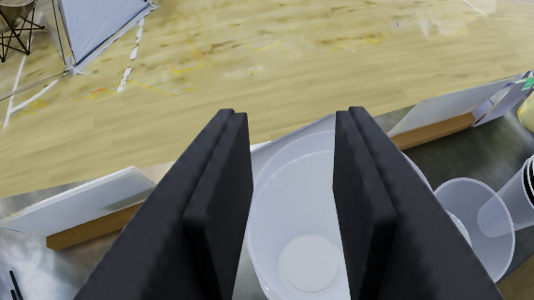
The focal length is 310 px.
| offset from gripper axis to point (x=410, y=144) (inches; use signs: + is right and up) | (7.6, -6.4) |
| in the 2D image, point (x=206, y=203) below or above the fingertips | below |
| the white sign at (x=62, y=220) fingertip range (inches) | 15.4 |
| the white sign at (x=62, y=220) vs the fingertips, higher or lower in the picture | lower |
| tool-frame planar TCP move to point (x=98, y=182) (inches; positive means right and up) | (-7.7, -4.8) |
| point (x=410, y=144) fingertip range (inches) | 17.3 |
